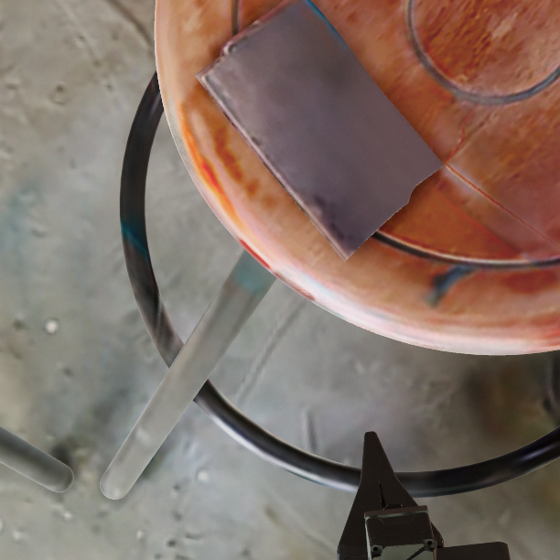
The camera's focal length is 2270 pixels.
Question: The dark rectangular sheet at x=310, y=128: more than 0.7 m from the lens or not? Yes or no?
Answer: Yes

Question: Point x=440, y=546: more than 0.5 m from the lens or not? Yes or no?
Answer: Yes

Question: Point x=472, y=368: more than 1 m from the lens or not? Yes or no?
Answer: Yes

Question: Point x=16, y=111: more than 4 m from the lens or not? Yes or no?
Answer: No

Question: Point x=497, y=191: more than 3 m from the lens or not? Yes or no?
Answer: No

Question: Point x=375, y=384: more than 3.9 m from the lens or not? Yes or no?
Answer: No

